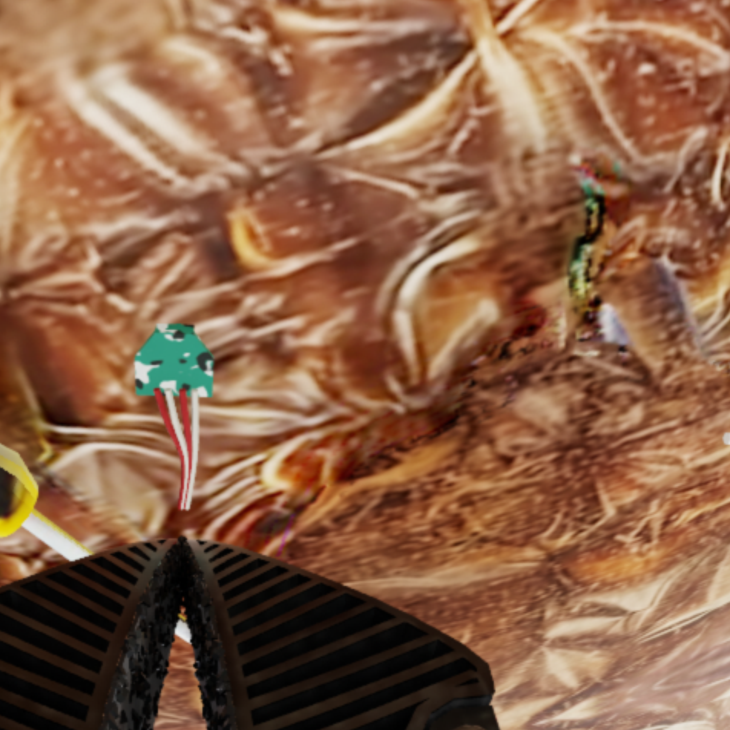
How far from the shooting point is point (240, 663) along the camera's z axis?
0.065m

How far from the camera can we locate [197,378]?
0.137 metres

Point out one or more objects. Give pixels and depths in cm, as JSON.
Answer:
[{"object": "small green circuit board", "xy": [180, 367], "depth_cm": 13.5}]

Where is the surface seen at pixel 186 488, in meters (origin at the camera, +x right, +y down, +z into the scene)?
(-0.040, 0.028, 0.158)

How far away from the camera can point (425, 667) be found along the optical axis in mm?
68

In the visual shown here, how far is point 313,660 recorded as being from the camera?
6.7 cm

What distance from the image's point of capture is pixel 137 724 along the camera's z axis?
2.73 inches

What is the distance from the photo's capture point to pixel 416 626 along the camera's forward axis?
0.074 meters

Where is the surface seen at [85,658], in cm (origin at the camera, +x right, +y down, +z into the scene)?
(-2.6, 2.9, 6.4)

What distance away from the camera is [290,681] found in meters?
0.066

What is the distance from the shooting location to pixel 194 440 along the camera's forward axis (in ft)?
0.482
